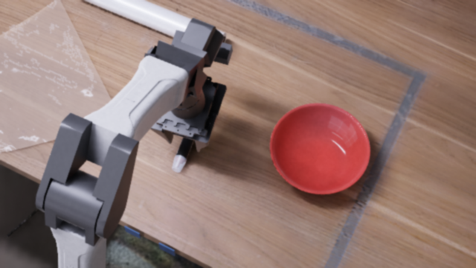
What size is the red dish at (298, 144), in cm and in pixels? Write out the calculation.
Real size ≈ 16.2 cm
Opposite edges: (270, 148), (370, 148)
Size in the image = 370 − 270 = 100 px
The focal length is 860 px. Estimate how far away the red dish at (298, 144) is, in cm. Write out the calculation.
Depth = focal length × real size ÷ size in the image = 860 × 16.2 ÷ 100 = 139.3 cm
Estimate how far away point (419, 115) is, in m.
1.486
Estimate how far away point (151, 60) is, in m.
1.135
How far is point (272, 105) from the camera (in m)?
1.489
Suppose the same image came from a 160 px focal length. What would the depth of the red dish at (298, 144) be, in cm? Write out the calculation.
Depth = focal length × real size ÷ size in the image = 160 × 16.2 ÷ 100 = 25.9 cm
